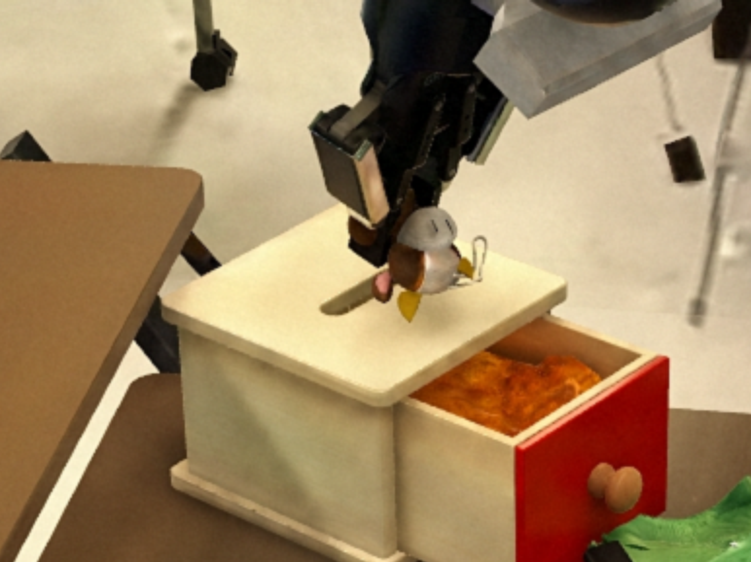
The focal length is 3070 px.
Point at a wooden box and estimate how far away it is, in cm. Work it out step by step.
Pixel: (339, 483)
Edge pixels: (179, 333), (667, 489)
Size in pixels = √((667 - 179)² + (489 - 333)²) = 512 px
True size ≈ 25.6 cm
Depth = focal length × true size / size in pixels = 3070 × 25.6 / 512 = 153.5 cm
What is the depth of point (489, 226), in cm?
345.8
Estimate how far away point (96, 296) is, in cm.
152.9
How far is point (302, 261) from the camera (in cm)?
158.4
